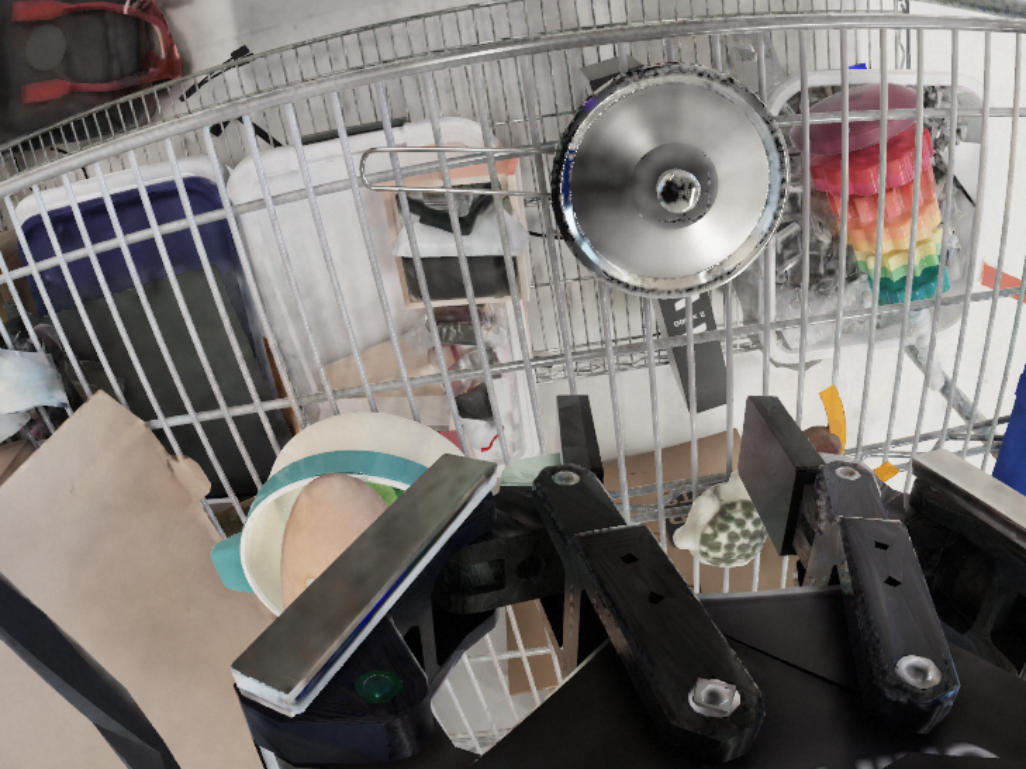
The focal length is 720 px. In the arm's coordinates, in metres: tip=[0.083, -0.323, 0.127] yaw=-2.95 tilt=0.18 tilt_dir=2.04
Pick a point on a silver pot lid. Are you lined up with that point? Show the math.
Silver pot lid: at (698, 188)
Where the gripper would land: (597, 236)
Gap right in the image ≈ 0.037 m
Gap up in the image ≈ 0.026 m
Image right, in the arm's axes = (cos(yaw), sin(yaw)) = (cos(-2.95), sin(-2.95)) = (-0.982, -0.190)
Image up, in the arm's axes = (-sin(yaw), cos(yaw)) = (0.190, -0.982)
Move = gap right × image right + gap up × image up = 0.037 × (-0.982, -0.190) + 0.026 × (0.190, -0.982) = (-0.031, -0.033) m
Target = tip + move = (0.083, -0.323) + (-0.031, -0.033) = (0.052, -0.356) m
Length of the move = √((-0.031)² + (-0.033)²) = 0.045 m
Lined up (within 0.02 m)? 0.045 ≥ 0.02, so no
